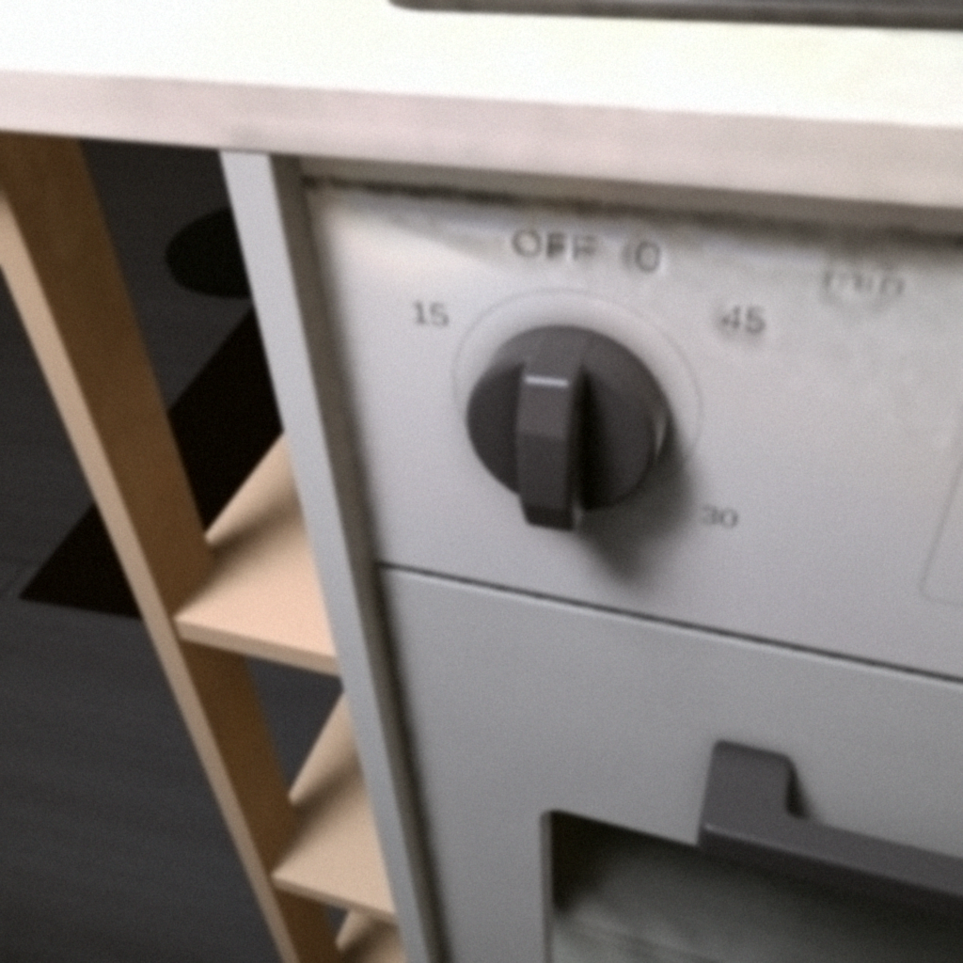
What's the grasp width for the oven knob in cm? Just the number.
4.0

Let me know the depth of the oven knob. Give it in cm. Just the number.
18.6

